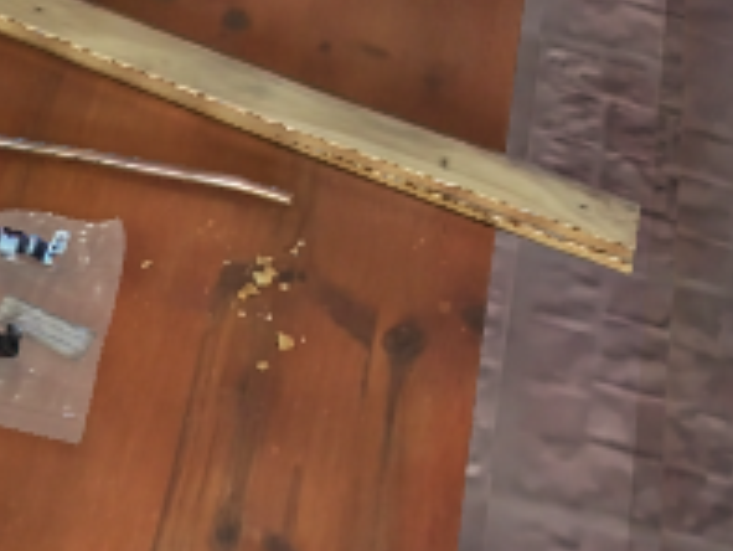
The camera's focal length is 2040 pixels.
What's the distance to the clear plastic bag at (5,288) from the camera position?
[a] 0.73 meters
[b] 1.33 meters
Answer: b
camera distance: the spot at pixel (671,314) less than the spot at pixel (325,102)?
[a] No
[b] Yes
Answer: a
What's the spatial distance between the spot at pixel (515,262) and the clear plastic bag at (5,288)?
[a] 1.27 meters
[b] 4.46 meters
[c] 2.38 meters
Answer: a
the depth at the spot at pixel (571,150)?
[a] 1.58 meters
[b] 2.68 meters
[c] 4.55 meters
[d] 0.93 meters
Answer: b
